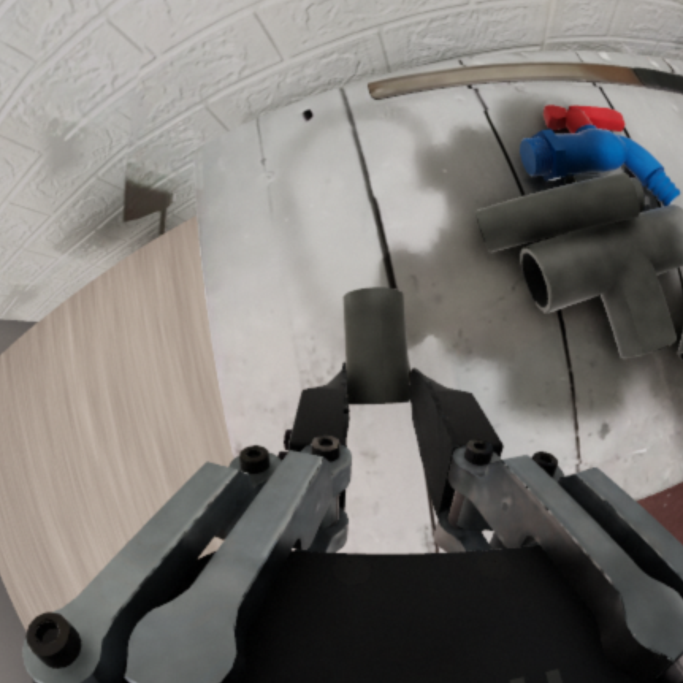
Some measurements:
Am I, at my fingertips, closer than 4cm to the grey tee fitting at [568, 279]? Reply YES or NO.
NO
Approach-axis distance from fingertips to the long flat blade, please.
10.1cm
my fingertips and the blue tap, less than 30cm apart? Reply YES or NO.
YES
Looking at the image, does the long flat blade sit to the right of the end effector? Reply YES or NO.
YES
